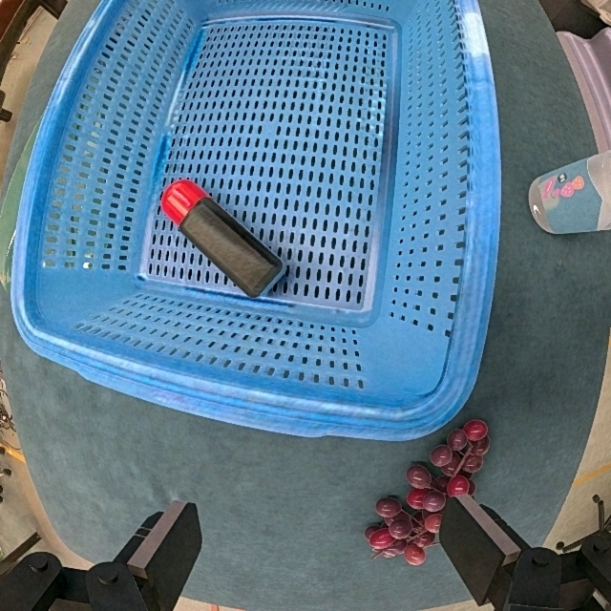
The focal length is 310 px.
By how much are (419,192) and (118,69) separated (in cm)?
22.8

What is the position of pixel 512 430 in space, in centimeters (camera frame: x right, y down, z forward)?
(18.8, 11.3, 22.0)

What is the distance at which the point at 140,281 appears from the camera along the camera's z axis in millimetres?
220

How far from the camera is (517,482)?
8.81 inches

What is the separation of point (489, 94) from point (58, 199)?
247 millimetres

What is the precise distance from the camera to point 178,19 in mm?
172

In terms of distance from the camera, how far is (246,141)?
214 mm

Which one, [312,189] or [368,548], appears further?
[368,548]

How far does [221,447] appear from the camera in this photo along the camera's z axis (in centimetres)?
23.4

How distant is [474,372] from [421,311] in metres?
0.044

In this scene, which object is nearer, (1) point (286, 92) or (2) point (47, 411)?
(1) point (286, 92)

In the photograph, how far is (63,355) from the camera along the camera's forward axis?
0.125 m

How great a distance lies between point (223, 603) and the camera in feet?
0.843

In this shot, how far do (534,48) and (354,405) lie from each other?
408mm

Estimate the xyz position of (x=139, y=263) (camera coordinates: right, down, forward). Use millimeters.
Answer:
(-132, -34, 219)

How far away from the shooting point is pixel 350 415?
0.121 m

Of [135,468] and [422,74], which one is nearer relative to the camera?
[422,74]
